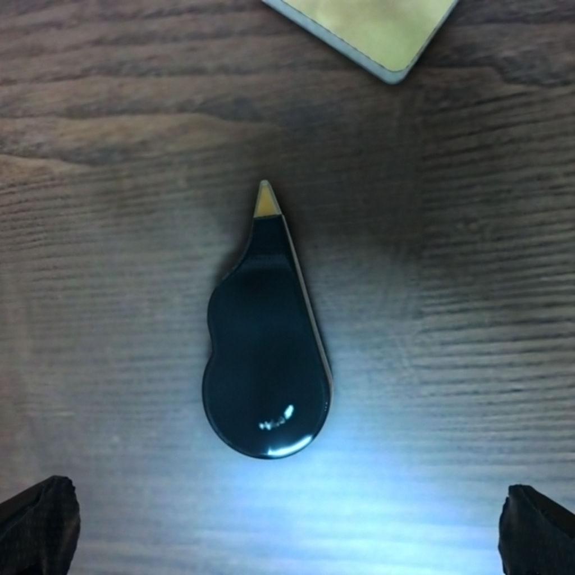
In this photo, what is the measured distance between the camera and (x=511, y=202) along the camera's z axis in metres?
0.17

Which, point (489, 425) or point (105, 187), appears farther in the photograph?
point (105, 187)

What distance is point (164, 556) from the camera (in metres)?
0.19

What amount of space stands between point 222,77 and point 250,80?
0.038 feet

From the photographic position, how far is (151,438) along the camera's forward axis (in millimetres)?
193

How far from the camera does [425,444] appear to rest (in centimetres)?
17.4

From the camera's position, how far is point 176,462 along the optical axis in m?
0.19

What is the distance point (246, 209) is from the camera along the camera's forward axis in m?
0.18

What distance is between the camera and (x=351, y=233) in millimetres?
177

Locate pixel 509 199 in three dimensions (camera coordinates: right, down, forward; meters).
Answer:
(0.080, -0.032, 0.167)

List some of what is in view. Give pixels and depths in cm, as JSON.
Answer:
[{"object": "black correction tape", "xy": [270, 342], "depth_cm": 16.7}]

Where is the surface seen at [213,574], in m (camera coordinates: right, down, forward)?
(-0.030, 0.117, 0.189)

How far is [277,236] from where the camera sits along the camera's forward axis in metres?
0.17

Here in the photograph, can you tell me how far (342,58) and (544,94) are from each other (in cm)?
7.3

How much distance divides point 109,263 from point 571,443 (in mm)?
189

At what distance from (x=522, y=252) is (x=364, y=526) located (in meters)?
0.12

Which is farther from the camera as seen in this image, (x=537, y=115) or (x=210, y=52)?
(x=210, y=52)
